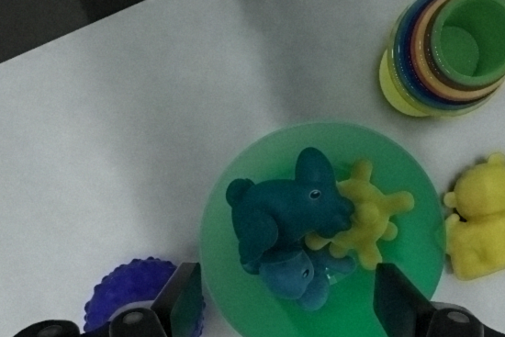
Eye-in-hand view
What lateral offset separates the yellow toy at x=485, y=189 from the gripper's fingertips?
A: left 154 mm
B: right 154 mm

B: right 154 mm

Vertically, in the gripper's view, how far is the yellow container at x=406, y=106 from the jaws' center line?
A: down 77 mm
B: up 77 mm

B: up 77 mm

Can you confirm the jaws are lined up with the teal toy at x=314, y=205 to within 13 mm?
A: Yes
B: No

B: No

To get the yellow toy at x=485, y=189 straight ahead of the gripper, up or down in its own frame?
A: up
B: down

A: up

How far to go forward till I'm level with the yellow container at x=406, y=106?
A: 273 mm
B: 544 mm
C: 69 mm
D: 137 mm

D: 137 mm

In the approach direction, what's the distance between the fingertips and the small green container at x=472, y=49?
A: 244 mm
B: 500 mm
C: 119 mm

C: 119 mm

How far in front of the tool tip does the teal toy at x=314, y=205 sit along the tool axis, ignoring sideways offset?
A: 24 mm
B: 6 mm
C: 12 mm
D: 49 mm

D: 49 mm

